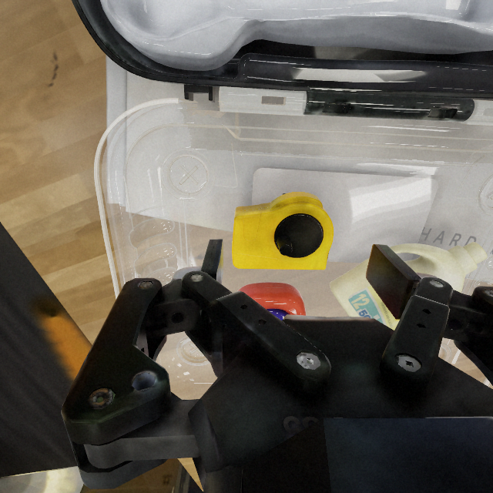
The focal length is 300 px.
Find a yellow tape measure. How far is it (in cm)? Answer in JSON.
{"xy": [288, 229], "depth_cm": 18.3}
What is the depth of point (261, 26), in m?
0.134
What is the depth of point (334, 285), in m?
0.214
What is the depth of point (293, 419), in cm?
6.8
